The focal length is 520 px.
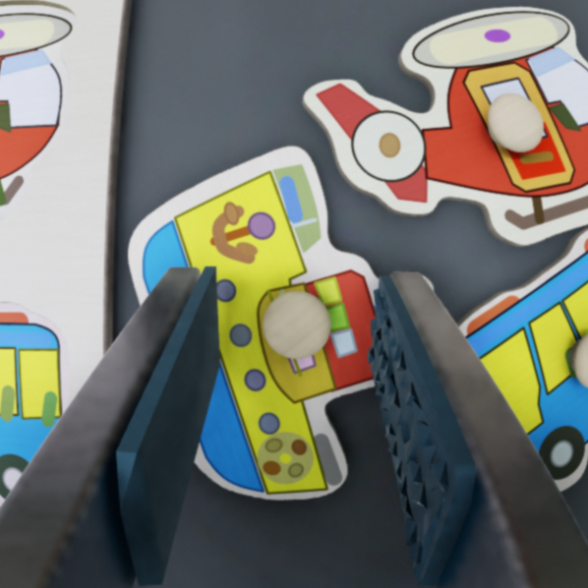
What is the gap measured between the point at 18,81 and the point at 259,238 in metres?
0.074

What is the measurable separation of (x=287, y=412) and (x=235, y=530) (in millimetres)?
33

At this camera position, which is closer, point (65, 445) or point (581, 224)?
point (65, 445)

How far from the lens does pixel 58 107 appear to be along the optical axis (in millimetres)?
110

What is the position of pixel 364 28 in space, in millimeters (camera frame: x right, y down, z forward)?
(18, -65, 114)

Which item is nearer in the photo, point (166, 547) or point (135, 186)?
point (166, 547)

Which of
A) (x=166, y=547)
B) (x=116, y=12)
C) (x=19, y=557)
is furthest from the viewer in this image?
(x=116, y=12)

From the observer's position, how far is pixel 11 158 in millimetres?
109

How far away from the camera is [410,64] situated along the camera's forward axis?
111mm

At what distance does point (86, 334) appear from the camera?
0.354 feet

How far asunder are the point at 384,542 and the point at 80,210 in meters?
0.107

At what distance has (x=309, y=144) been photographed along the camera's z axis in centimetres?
11.4

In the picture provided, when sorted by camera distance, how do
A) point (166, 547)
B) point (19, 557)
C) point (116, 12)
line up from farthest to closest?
point (116, 12)
point (166, 547)
point (19, 557)

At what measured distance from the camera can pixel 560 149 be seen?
112mm

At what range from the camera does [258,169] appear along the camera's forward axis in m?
0.111

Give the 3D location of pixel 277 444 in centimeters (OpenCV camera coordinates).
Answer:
(-0.3, 3.4, 11.2)

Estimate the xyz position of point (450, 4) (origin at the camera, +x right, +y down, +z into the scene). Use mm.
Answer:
(41, -74, 115)

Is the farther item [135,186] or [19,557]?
[135,186]

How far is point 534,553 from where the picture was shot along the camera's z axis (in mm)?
33

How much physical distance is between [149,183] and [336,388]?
6.3cm

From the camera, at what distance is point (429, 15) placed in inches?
4.51

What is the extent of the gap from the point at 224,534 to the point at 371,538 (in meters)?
0.036

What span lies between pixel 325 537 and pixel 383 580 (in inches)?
0.81
